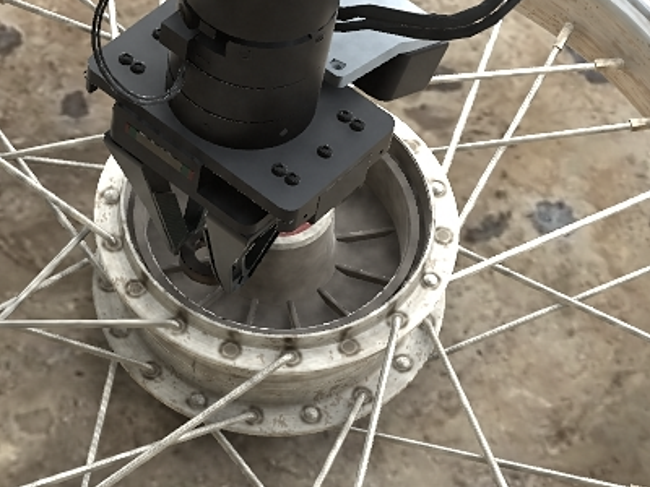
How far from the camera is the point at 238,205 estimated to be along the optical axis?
822 millimetres

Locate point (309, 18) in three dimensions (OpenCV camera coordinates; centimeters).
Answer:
(-0.5, -7.7, 76.7)

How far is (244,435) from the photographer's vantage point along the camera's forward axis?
0.958 metres

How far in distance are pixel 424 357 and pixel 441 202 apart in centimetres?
6.7

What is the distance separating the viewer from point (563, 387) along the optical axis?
0.987m

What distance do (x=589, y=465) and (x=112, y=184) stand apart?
236 mm

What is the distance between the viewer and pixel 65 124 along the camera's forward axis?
1.047 m

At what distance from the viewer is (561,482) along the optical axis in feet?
3.145

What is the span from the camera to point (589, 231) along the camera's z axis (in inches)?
40.95

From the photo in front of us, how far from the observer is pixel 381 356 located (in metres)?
0.943

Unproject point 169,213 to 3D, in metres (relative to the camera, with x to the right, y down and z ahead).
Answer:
(-0.061, -0.012, 0.872)

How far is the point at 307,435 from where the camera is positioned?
3.152ft

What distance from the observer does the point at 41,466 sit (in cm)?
94.4

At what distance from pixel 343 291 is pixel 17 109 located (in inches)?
8.00

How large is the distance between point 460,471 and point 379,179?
0.424 ft

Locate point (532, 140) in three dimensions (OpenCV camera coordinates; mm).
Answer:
(93, -46, 1008)
